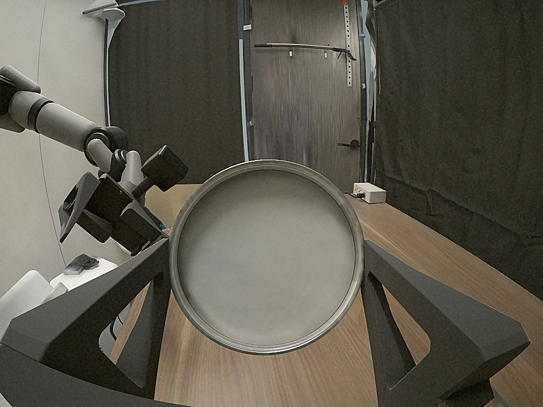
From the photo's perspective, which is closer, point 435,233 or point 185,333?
point 185,333

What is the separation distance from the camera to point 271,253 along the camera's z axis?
4.63 inches

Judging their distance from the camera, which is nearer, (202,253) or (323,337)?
(202,253)

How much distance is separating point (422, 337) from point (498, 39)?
2.515 ft

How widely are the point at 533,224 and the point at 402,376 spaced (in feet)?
2.05

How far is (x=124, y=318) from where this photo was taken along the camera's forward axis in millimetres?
1056

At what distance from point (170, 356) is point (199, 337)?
0.05 meters

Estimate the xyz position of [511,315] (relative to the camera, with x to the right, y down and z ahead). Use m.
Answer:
(0.405, 0.189, 0.291)

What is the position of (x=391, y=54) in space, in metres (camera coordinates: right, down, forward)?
(0.469, -0.581, 0.859)

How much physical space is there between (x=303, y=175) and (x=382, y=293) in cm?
6.4

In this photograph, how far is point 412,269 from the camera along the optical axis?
3.04 inches

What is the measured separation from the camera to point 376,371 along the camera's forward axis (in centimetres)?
8.5

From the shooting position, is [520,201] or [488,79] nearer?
[520,201]

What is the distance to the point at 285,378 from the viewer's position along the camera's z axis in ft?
0.90

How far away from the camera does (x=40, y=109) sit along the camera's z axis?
1.037 feet

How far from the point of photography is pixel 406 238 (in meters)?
0.62

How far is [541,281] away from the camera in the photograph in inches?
13.73
